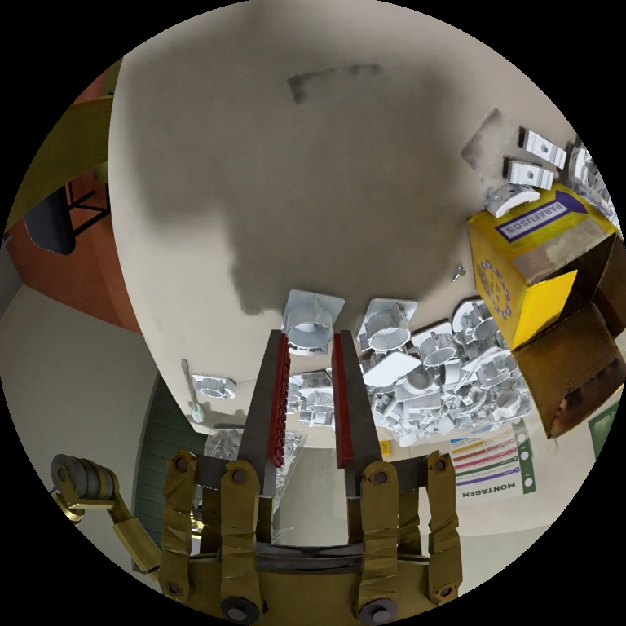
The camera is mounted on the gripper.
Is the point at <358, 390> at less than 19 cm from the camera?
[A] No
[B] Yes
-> B
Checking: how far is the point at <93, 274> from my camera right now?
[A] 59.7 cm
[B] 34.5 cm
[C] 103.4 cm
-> C
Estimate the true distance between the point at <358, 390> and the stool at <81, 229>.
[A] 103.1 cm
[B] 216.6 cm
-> A
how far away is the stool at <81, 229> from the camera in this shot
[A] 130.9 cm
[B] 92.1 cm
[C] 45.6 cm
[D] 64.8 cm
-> C
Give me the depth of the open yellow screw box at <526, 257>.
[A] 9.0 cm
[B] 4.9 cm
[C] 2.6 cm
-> B
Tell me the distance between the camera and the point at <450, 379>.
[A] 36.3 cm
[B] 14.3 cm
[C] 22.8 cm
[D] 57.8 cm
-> B
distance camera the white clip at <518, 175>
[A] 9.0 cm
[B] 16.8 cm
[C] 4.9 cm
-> C
